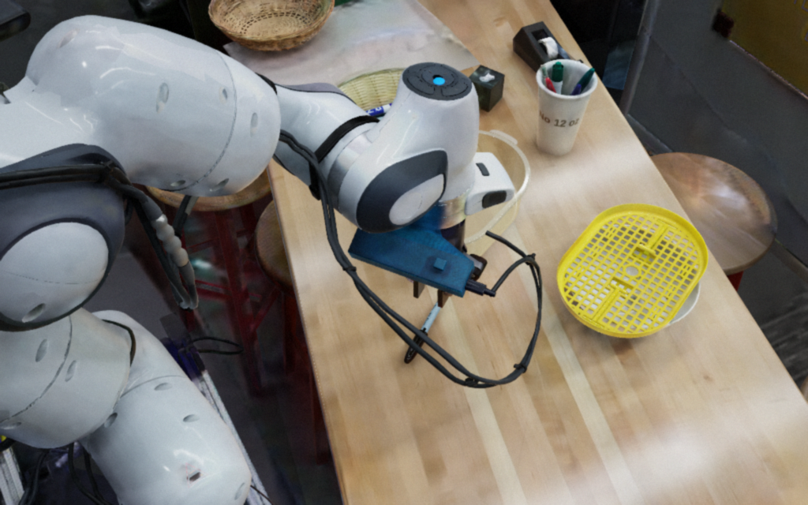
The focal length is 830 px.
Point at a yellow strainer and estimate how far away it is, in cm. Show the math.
Pixel: (659, 215)
Opposite edges: (580, 235), (682, 304)
Apparent span = √((682 - 580)² + (304 - 235)²) = 123 px
True span ≈ 15.8 cm
Distance = focal length · true span / apparent span = 830 · 15.8 / 123 = 106.6 cm
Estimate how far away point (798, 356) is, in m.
2.233
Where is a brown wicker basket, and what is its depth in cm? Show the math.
Pixel: (278, 42)
Opposite edges: (215, 26), (323, 26)
Apparent span = 323 - 215 = 108 px
True span ≈ 18.7 cm
Distance = focal length · true span / apparent span = 830 · 18.7 / 108 = 143.7 cm
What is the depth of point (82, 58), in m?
0.504
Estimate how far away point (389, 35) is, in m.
1.538
